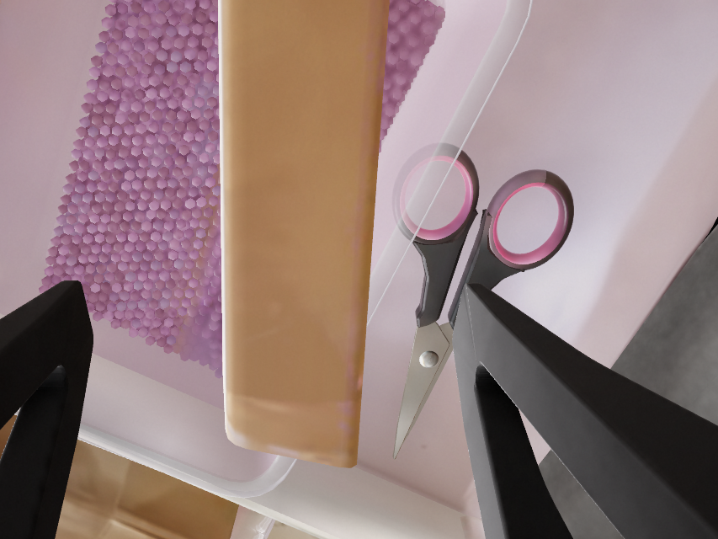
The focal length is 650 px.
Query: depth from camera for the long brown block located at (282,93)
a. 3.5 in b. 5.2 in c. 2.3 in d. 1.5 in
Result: b
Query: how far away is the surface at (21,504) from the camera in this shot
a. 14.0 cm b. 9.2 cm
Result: b
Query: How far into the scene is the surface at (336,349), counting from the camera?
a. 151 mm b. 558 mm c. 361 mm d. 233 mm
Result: a
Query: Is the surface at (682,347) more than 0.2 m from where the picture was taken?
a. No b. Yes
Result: b
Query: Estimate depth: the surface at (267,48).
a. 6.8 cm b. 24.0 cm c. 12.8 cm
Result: c
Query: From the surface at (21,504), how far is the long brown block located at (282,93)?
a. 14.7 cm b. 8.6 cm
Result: b
